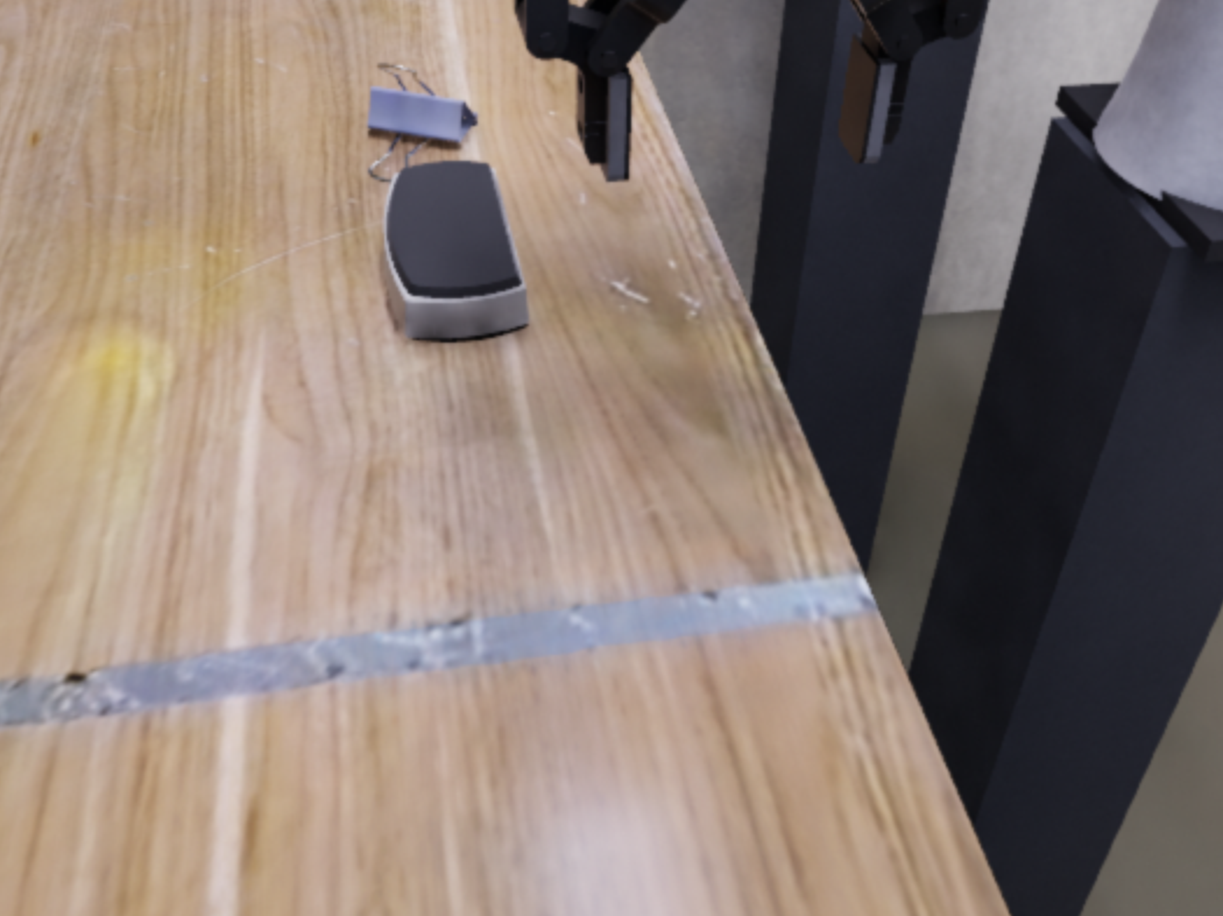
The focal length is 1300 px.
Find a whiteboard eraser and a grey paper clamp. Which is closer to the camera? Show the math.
Whiteboard eraser: pixel (443, 224), depth ≈ 59.2 cm
Grey paper clamp: pixel (432, 122), depth ≈ 69.4 cm
Compare the depths: 59.2 < 69.4
Closer to the camera: whiteboard eraser
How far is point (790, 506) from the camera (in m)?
0.503
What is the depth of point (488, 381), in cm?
54.9
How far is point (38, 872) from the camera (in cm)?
36.5
